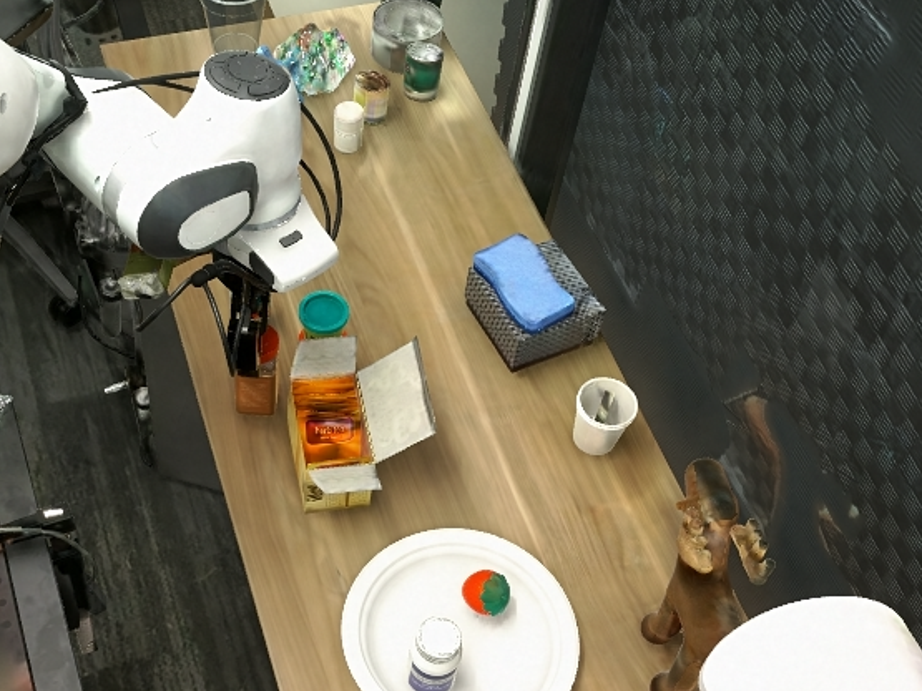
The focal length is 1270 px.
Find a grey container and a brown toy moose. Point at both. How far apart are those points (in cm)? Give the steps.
Grey container: pixel (386, 47), depth ~ 165.1 cm
Brown toy moose: pixel (713, 602), depth ~ 110.1 cm
Difference in the image plane ~ 67.3 cm
Depth difference = 165.1 - 110.1 = 55.0 cm
Straight-line distance = sqrt(difference in the image plane**2 + depth difference**2) = sqrt(67.3**2 + 55.0**2) = 86.9 cm
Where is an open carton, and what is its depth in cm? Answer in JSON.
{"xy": [391, 421], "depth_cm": 122.1}
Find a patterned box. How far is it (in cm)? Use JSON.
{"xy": [575, 284], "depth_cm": 138.5}
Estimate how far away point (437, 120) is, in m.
1.62
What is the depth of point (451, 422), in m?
1.34
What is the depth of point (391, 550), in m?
1.22
